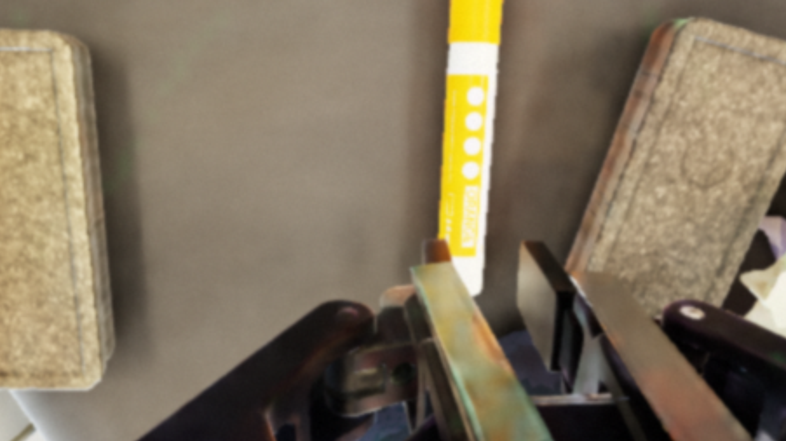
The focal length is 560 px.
How far do the arm's fingertips sit from pixel <318, 293> in m? Round it. Return JSON. -> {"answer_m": 0.09}
